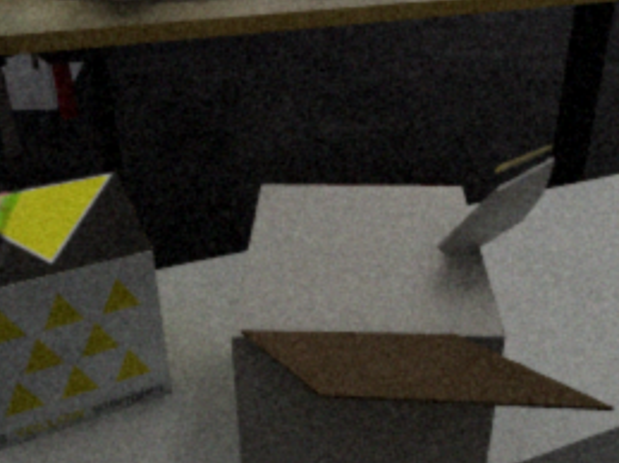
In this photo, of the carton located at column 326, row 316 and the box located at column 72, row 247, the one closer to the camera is the carton.
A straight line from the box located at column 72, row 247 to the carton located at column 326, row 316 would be one hundred eighty-four millimetres long.
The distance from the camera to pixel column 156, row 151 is two thousand two hundred eleven millimetres.
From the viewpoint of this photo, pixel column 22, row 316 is four hundred forty-eight millimetres away.
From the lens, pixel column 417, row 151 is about two thousand one hundred eighty-five millimetres away.
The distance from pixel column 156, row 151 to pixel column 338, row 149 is five hundred forty-one millimetres.
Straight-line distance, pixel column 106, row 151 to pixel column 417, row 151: one thousand one hundred sixty-three millimetres.
